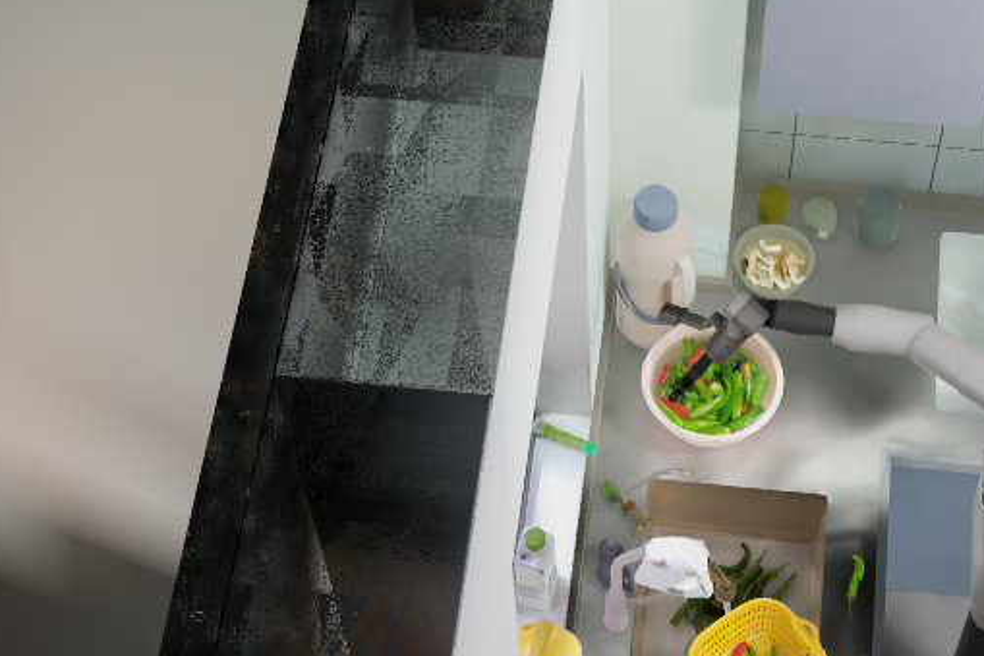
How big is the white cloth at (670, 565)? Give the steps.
Actual size ≈ 12.9 cm
Edges: (642, 561), (711, 571)
Apparent size = √((711 - 642)² + (571 - 561)²) = 70 px
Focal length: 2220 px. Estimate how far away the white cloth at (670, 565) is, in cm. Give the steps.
Depth = focal length · actual size / apparent size = 2220 · 12.9 / 70 = 409.1 cm
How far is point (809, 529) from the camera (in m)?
4.548
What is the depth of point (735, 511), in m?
4.524
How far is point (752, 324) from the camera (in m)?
4.276
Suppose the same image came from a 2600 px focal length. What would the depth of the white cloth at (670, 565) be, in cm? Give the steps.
Depth = focal length · actual size / apparent size = 2600 · 12.9 / 70 = 479.1 cm
